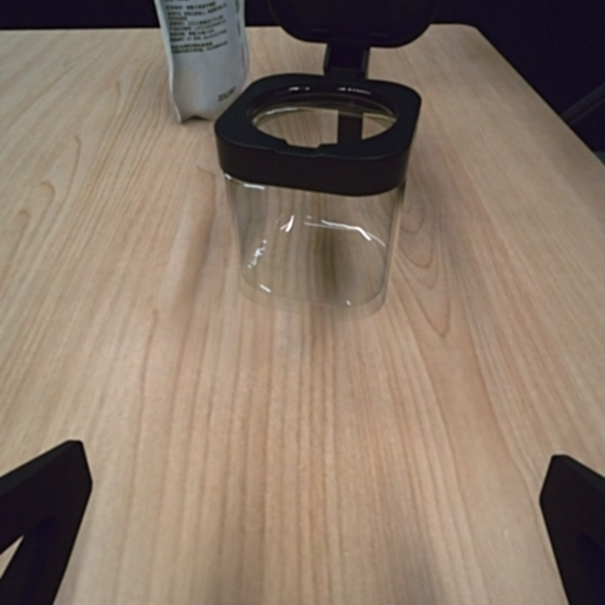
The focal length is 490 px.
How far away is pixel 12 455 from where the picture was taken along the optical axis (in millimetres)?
173

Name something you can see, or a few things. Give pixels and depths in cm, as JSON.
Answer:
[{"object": "jar", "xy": [307, 177], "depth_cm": 17.0}]

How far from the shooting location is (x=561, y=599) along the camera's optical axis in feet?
0.46

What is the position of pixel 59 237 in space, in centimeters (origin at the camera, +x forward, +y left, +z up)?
(26.8, 13.3, 3.6)

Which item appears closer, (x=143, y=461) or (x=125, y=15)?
(x=143, y=461)

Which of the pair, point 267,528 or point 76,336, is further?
point 76,336

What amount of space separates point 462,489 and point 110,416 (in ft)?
0.42

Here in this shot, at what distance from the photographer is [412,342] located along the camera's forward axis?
21.0cm

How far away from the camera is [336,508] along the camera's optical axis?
0.16 meters

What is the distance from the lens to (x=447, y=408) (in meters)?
0.19

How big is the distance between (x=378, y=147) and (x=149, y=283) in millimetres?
132

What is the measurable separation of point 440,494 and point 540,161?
0.25 metres

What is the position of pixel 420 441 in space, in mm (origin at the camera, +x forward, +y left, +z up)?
(176, -43, -50)

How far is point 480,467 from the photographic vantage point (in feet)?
0.55

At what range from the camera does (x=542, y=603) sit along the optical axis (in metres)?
0.14

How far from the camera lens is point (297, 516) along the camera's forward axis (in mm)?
157

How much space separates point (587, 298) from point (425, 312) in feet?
0.26

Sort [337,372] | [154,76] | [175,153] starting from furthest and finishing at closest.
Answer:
[154,76] → [175,153] → [337,372]
